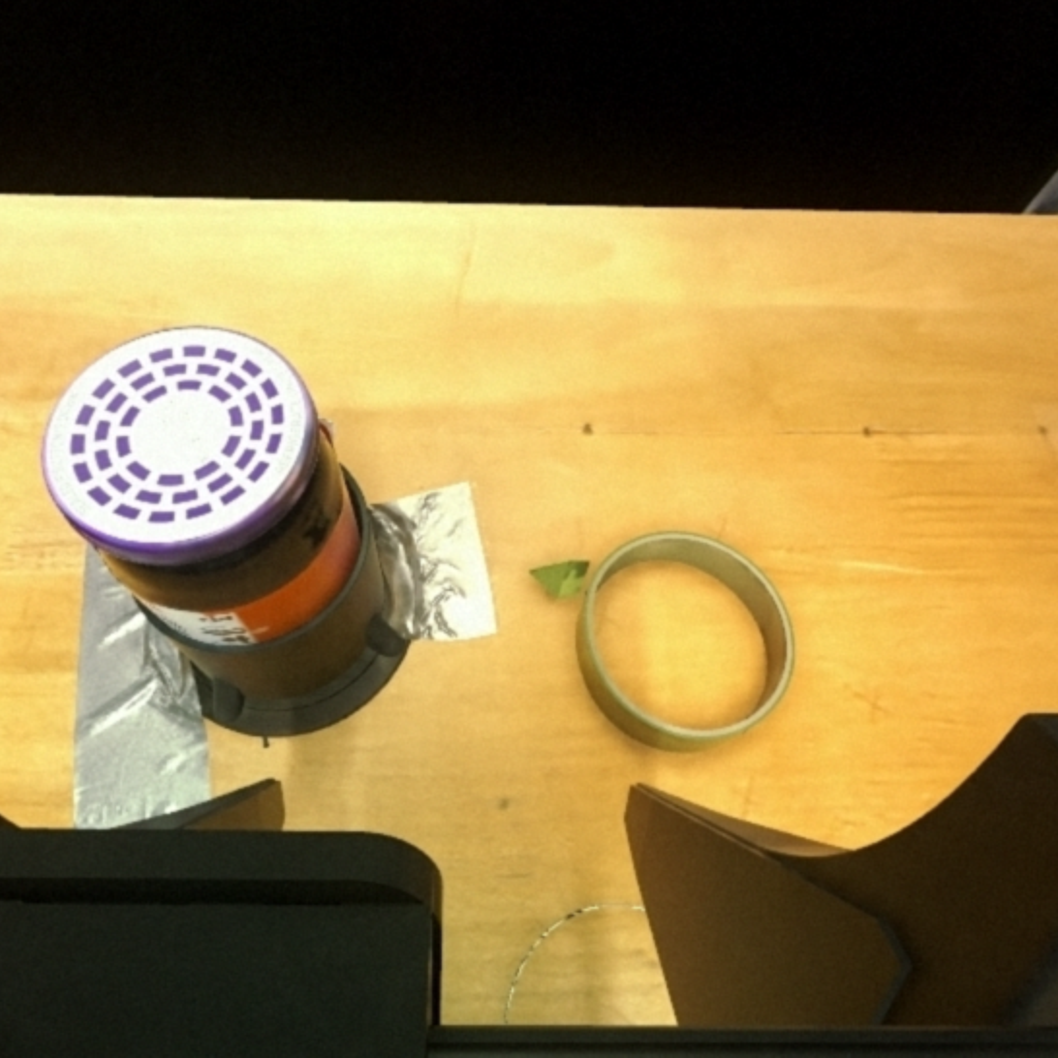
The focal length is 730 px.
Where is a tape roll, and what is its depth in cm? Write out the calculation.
Position in the image: (657, 735)
Edge pixels: (632, 538), (732, 739)
Span in the image = √((732 − 632)² + (739 − 538)²) = 225 px
True span ≈ 8.2 cm
Depth = focal length × true span / span in the image = 730 × 8.2 / 225 = 26.6 cm
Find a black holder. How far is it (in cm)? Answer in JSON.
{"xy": [353, 653], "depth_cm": 27.5}
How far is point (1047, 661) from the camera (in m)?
0.303
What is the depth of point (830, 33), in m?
0.600
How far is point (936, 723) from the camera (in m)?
0.290
